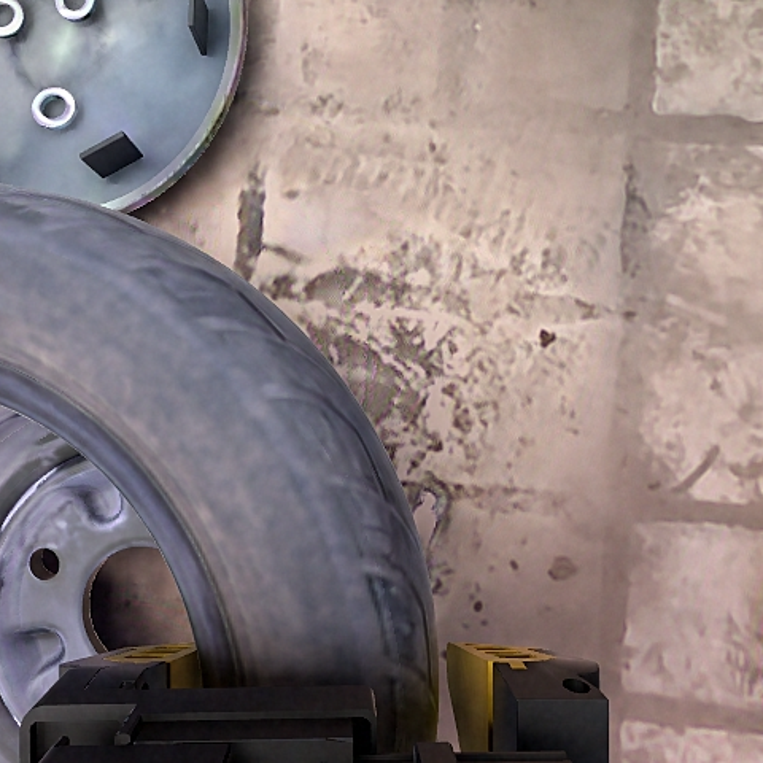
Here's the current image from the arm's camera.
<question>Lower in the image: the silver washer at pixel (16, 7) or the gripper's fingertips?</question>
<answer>In the image, the gripper's fingertips appear lower than the silver washer at pixel (16, 7).</answer>
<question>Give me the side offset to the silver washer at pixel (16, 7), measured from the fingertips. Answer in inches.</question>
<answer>6.7 in left or so.</answer>
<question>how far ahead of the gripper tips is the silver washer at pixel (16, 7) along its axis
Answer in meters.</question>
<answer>Estimated 0.085 m.</answer>
